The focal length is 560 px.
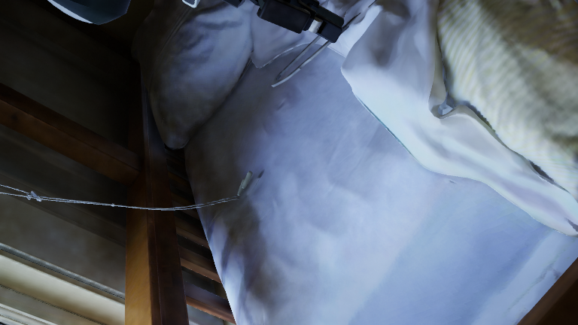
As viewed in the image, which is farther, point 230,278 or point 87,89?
point 87,89

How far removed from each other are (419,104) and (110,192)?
2.662 feet

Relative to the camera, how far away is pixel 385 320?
2.128 feet

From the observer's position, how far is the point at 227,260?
0.815 meters

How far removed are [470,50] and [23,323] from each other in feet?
2.241

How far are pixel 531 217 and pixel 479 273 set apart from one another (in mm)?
87

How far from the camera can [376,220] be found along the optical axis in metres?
0.624

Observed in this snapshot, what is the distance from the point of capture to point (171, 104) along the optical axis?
1.212 metres

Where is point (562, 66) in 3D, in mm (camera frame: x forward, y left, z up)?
(490, -238, 84)

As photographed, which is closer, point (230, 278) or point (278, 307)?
point (278, 307)

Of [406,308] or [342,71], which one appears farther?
[406,308]

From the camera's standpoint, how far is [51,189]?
3.386 ft

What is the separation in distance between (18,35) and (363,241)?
1522 mm

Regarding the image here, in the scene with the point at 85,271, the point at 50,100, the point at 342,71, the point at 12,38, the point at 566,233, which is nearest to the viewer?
the point at 342,71

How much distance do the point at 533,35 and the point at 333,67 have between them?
41.2 centimetres

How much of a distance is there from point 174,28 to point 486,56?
0.933 metres

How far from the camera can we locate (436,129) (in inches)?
21.85

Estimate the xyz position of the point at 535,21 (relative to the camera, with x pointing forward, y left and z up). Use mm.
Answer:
(504, -221, 126)

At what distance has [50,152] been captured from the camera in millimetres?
1163

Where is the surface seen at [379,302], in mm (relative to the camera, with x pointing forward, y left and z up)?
(637, -103, -158)

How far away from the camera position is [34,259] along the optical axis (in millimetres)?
812

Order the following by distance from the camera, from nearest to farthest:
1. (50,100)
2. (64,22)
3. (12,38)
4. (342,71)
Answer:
1. (342,71)
2. (50,100)
3. (12,38)
4. (64,22)

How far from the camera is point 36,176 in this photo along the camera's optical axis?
1039mm
